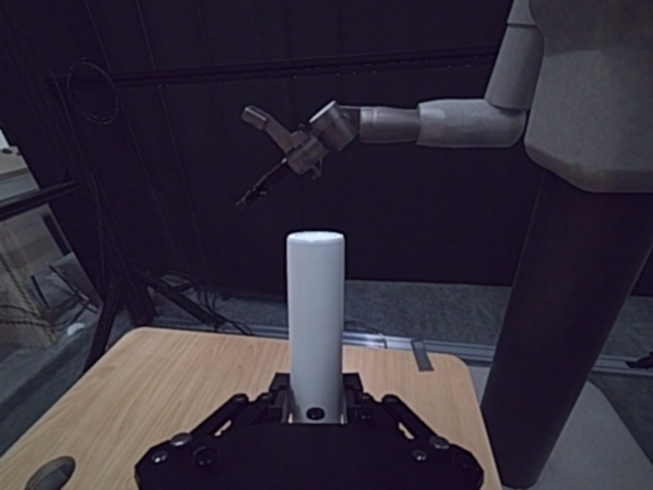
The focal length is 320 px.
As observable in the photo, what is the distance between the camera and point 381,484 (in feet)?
0.249

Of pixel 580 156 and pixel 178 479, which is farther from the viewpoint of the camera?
pixel 580 156

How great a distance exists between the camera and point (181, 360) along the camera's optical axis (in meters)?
0.516

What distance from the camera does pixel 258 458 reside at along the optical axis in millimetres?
84

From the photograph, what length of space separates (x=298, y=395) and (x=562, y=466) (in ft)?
2.610

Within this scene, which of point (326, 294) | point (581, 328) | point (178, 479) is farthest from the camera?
point (581, 328)

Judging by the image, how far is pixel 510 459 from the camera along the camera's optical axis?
574 millimetres

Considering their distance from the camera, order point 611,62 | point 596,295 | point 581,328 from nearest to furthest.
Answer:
point 611,62, point 596,295, point 581,328

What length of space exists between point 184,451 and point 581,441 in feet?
2.979

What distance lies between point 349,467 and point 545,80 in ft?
1.548

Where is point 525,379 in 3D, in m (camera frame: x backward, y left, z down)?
(-0.493, -0.310, 0.210)

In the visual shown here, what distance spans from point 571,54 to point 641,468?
0.798m

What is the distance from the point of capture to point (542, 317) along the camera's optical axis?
1.442 feet

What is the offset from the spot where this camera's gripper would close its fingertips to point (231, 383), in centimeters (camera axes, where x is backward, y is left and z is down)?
(-31.7, 13.7, 13.7)

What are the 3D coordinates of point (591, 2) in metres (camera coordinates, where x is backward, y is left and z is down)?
(-0.283, -0.237, -0.218)

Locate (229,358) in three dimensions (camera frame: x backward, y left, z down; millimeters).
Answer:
(-514, 158, 185)

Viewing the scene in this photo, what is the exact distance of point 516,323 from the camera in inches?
18.97

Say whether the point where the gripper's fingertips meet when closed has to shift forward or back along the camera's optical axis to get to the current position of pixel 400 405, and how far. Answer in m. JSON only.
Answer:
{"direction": "back", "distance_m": 0.035}

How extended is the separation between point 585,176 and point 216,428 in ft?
1.287

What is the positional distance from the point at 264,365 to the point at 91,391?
25.6 cm

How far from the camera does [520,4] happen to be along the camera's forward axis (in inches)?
19.58

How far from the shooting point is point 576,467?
0.634 m

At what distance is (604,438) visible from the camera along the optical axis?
68.0 centimetres

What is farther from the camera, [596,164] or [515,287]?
[515,287]

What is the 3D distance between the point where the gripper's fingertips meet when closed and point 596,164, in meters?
0.343

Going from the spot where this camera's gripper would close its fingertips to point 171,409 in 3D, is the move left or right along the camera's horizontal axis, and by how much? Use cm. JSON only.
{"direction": "left", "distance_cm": 21.1}

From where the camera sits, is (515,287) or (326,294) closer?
(326,294)
